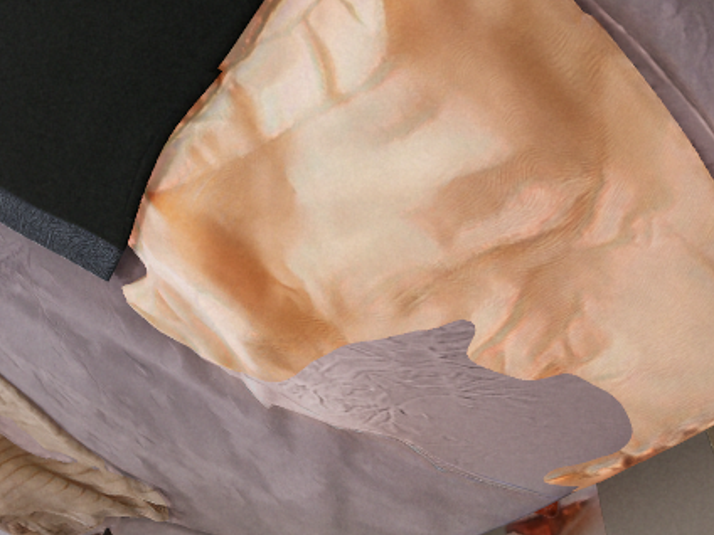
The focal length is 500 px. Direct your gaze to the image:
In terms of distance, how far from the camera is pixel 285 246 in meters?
0.29

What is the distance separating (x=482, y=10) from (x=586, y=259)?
163 mm

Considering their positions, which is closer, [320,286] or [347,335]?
[320,286]

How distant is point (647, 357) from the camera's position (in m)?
0.33

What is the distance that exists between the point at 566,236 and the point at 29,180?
33.1cm

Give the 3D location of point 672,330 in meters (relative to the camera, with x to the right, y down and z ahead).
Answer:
(0.231, 0.047, 0.313)

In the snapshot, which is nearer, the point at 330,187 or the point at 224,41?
the point at 224,41

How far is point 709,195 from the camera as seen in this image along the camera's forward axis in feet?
0.78

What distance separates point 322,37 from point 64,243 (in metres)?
0.23

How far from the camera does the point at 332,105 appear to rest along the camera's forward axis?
8.84 inches

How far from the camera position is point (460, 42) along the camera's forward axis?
0.20 m

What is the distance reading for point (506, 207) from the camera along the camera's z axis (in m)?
0.26

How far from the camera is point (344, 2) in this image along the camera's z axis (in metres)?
0.19

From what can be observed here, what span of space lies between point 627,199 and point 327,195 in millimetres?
166

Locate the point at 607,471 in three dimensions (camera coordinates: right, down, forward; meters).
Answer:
(0.264, 0.219, 0.454)

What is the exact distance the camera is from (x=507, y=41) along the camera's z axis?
0.20m

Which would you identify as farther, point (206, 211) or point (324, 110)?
point (206, 211)
